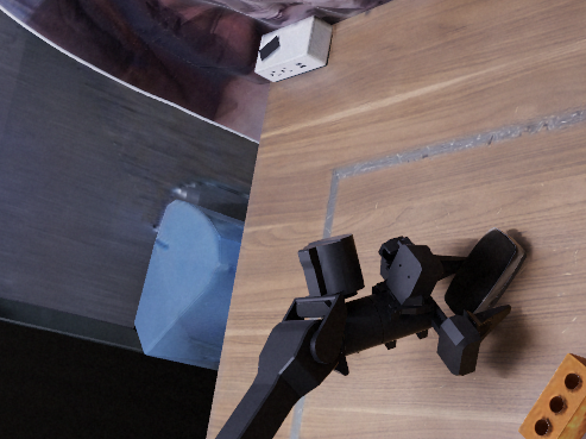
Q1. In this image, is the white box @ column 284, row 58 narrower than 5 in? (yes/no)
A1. Yes.

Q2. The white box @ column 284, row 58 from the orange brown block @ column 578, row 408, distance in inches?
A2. 31.8 in.

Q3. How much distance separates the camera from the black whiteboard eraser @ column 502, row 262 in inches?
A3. 41.1 in.

